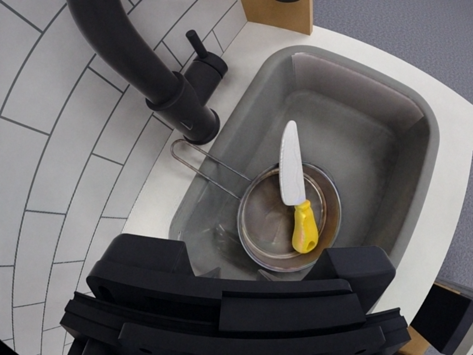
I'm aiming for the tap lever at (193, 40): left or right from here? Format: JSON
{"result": "left"}

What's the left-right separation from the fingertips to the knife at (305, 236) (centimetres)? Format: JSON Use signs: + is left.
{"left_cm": -5.9}

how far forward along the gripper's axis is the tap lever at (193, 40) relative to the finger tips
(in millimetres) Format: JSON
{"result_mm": 49}

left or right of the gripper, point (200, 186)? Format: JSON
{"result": "left"}

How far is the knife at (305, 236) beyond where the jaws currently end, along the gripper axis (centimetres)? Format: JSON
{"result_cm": 4.2}

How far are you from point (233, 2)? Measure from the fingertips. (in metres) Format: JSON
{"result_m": 0.249}

